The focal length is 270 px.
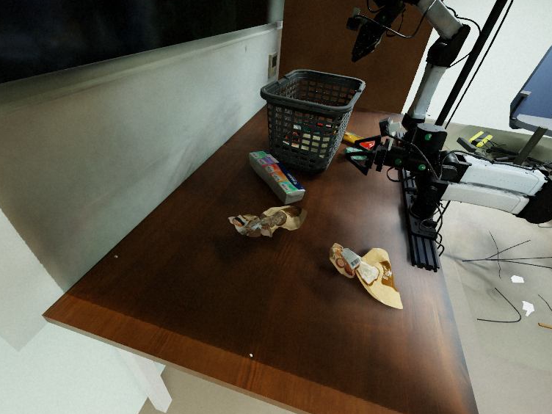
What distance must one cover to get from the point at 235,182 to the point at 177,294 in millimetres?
455

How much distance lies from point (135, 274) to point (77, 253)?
124mm

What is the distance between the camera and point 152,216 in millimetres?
771

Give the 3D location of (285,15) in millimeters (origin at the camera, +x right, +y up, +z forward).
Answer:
(51, 1083, 1519)

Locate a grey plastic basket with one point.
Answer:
(344, 112)

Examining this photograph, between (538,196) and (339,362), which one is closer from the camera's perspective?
(339,362)

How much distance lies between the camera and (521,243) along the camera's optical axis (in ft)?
6.304

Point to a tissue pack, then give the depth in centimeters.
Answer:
(284, 191), 83.1 centimeters

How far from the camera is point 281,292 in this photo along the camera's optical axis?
2.010 feet

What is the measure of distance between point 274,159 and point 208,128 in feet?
0.908

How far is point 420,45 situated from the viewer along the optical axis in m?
1.427

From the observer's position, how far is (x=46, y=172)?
471 millimetres

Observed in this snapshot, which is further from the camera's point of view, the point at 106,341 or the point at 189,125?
the point at 189,125

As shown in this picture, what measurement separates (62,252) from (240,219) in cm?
38.9

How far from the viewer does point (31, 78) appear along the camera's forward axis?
17.29 inches

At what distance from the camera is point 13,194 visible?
0.430 metres

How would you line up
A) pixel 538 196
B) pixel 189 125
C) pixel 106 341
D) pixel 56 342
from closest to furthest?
1. pixel 106 341
2. pixel 56 342
3. pixel 538 196
4. pixel 189 125

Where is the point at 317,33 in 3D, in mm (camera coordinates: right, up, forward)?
(235, 985, 1524)

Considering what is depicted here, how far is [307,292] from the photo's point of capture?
2.028ft
